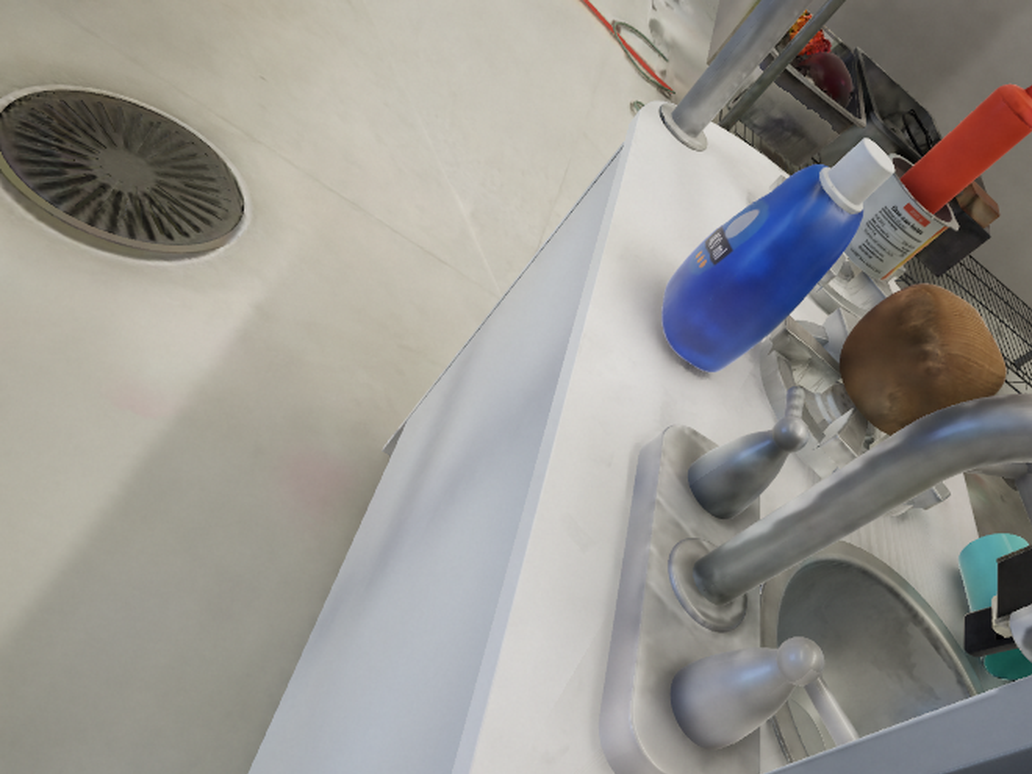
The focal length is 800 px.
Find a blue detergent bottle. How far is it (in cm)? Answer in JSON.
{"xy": [740, 271], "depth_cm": 36.7}
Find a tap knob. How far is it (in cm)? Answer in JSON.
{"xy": [754, 691], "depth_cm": 24.3}
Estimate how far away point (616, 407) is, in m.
0.356
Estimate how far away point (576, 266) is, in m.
0.490
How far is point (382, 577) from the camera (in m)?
0.501
